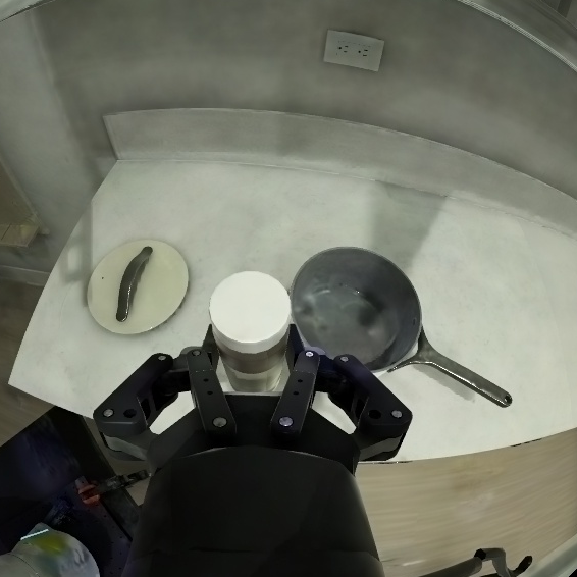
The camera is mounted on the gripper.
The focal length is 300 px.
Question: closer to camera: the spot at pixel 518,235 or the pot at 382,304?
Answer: The pot at 382,304.

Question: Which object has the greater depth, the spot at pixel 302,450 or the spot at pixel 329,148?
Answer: The spot at pixel 329,148.

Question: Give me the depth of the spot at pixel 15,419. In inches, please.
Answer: Approximately 40.2 inches.

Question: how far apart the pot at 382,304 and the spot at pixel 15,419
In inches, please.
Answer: Approximately 72.5 inches.

